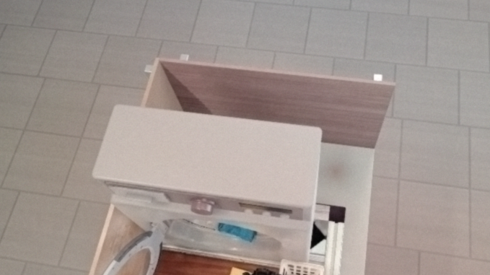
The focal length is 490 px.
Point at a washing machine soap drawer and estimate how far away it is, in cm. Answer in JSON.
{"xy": [157, 197], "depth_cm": 86.6}
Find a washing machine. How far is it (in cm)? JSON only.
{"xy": [273, 189], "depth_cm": 80.3}
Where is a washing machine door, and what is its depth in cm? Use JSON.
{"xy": [136, 265], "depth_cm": 102.5}
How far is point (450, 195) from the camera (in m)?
2.146
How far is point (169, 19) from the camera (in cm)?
267.2
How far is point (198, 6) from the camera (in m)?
2.696
